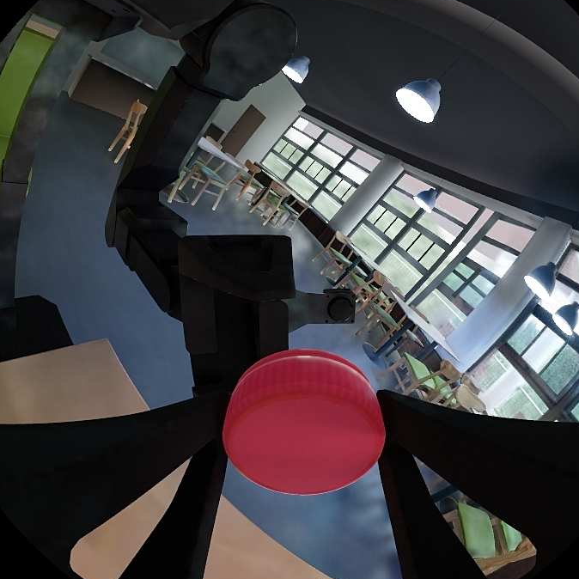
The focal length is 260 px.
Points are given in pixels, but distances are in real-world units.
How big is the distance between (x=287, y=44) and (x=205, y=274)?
0.992 ft

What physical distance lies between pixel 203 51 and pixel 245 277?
0.27 meters

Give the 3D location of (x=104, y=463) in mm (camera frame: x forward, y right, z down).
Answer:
(20, -21, 20)

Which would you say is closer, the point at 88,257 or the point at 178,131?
the point at 178,131

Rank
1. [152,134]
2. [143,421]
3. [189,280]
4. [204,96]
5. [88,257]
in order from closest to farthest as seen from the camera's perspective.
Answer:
[143,421], [189,280], [204,96], [152,134], [88,257]

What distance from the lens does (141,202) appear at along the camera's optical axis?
39.6 cm

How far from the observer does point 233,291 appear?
0.312ft

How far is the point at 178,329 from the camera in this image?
1.41m

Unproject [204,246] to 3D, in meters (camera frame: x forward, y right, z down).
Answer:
(0.126, -0.043, -0.021)

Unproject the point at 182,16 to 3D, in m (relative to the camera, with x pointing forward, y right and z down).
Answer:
(0.125, -0.099, -0.236)

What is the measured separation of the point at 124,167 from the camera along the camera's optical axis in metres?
0.33

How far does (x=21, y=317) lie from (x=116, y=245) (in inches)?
24.88

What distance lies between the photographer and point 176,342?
132.8cm

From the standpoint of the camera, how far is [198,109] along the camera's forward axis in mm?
260

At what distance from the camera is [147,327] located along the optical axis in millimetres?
1251

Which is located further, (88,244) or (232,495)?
(88,244)

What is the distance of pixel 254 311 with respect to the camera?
0.574ft

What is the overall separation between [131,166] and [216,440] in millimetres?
394

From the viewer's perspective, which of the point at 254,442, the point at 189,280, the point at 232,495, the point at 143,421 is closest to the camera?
the point at 143,421

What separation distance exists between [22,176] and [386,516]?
2024 millimetres

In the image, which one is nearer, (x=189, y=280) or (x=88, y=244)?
(x=189, y=280)

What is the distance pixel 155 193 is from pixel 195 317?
0.38m

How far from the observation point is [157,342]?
1.23 meters
